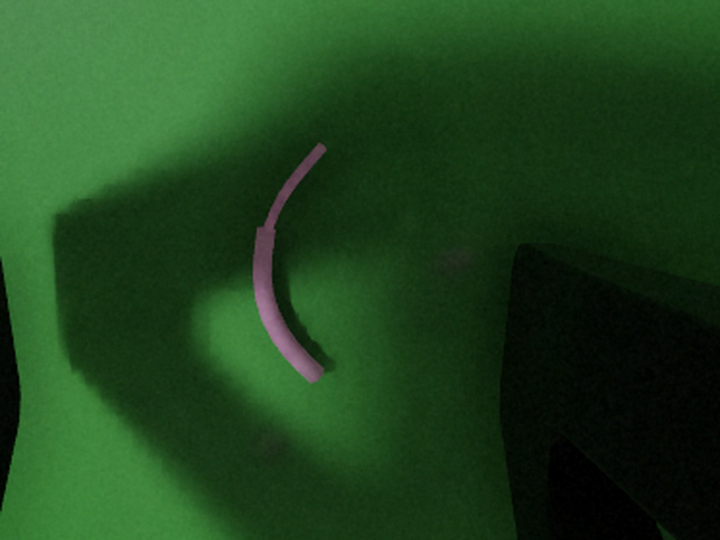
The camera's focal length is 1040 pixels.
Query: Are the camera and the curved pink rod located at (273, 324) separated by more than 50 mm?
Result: yep
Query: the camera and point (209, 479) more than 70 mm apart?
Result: yep
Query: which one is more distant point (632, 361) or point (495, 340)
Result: point (495, 340)
